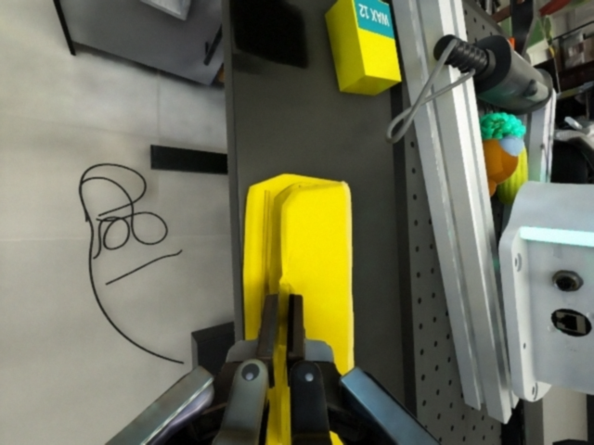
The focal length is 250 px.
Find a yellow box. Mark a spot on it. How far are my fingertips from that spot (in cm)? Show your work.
Where the fingertips would meet: at (283, 309), depth ≈ 13.9 cm
Yellow box: at (347, 20), depth ≈ 18.8 cm
Ahead = object depth − fingertip depth = 18.8 − 13.9 = 4.9 cm
Right of the fingertips ≈ 4.5 cm
Down from the fingertips ≈ -19.7 cm
Distance = √(ahead² + right² + down²) = √(4.9² + 4.5² + (-19.7)²) = 20.8 cm
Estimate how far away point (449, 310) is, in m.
0.274
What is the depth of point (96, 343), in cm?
68.5
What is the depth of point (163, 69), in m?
0.726
